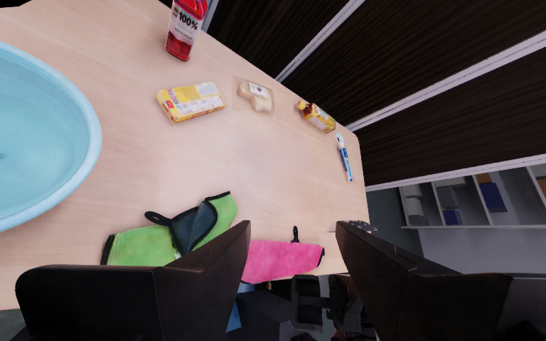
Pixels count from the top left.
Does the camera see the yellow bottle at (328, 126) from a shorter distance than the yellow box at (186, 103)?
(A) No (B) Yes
(A) No
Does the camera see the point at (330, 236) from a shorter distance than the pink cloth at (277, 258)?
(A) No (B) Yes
(A) No
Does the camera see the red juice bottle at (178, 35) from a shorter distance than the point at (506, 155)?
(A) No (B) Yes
(B) Yes
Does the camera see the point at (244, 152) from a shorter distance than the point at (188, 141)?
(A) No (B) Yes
(A) No
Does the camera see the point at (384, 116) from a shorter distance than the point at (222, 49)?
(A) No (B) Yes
(A) No
